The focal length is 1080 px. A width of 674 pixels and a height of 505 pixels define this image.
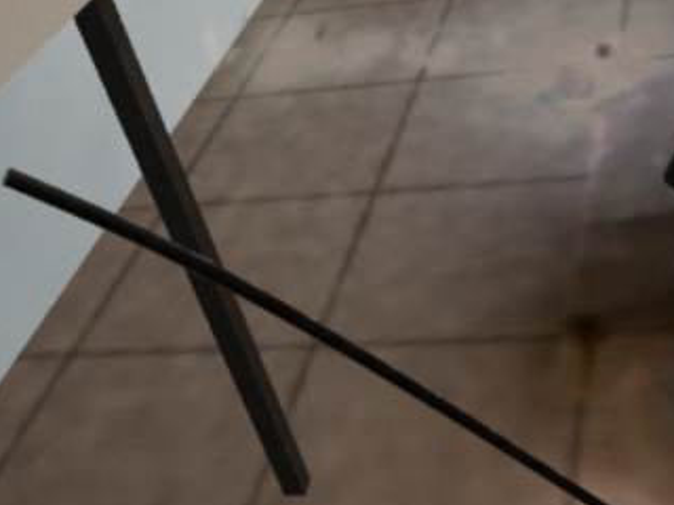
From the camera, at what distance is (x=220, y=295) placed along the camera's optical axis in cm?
118.0

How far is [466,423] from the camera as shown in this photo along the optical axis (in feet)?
1.933

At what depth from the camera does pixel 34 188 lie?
460mm

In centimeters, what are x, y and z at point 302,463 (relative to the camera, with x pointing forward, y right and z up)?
(135.8, -4.3, -26.7)

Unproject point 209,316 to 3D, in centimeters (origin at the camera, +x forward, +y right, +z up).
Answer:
(120.4, -13.8, -7.1)

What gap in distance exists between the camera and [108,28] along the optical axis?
1012 millimetres

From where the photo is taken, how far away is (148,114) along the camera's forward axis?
41.98 inches

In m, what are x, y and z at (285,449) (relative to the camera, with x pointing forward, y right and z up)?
(1.313, -0.062, -0.239)

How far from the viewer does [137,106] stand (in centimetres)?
105.4

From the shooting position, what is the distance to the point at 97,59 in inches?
40.67

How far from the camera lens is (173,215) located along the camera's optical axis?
112.6 cm

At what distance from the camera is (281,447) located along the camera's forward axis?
4.305ft
